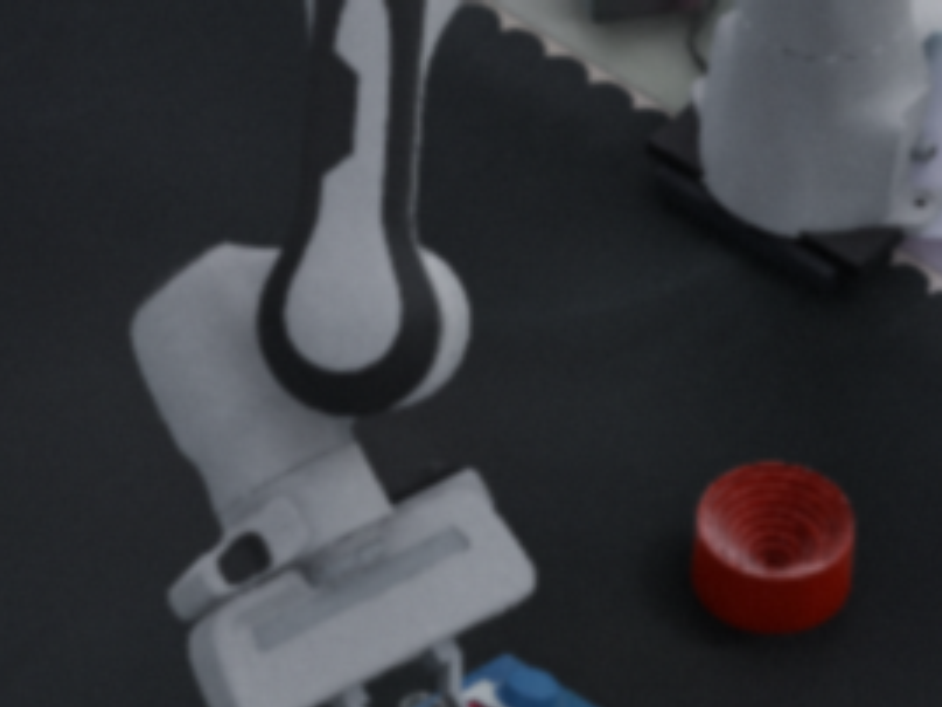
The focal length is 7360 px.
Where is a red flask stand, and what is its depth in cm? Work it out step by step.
Pixel: (789, 544)
Edge pixels: (693, 542), (850, 554)
Apparent size = √((850 − 693)² + (554 − 542)²) = 157 px
Real size ≈ 9.5 cm
Distance = focal length × real size / apparent size = 7360 × 9.5 / 157 = 445.4 cm
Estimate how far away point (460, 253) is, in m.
4.632
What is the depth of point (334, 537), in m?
4.087
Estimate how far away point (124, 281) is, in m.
4.587
